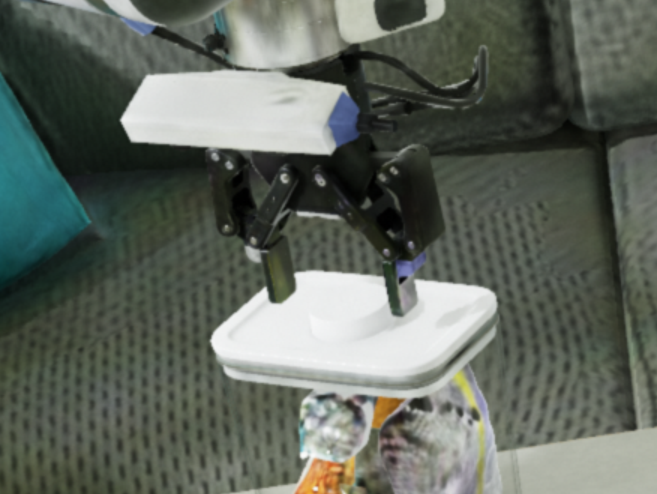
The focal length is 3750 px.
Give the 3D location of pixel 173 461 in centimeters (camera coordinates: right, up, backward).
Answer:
(-10.6, -14.6, -255.7)

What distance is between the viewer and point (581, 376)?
103.59 inches

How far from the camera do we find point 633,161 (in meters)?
2.959

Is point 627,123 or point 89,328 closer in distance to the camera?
point 89,328

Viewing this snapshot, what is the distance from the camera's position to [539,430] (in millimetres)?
2559

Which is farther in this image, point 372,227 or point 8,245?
point 8,245

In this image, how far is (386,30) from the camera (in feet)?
7.059

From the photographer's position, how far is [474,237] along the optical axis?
284.0 centimetres

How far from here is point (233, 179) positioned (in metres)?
2.255

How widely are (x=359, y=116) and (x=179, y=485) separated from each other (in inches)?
21.16

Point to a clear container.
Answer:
(392,458)

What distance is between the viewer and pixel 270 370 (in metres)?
2.235

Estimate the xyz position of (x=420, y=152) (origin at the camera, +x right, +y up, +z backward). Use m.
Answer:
(0.053, 0.055, -2.171)

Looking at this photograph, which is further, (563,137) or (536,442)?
(563,137)

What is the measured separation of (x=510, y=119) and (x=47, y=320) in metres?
0.434

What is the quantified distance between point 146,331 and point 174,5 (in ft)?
2.268

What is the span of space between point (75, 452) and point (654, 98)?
63.3cm

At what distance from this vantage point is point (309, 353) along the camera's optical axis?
7.283 ft
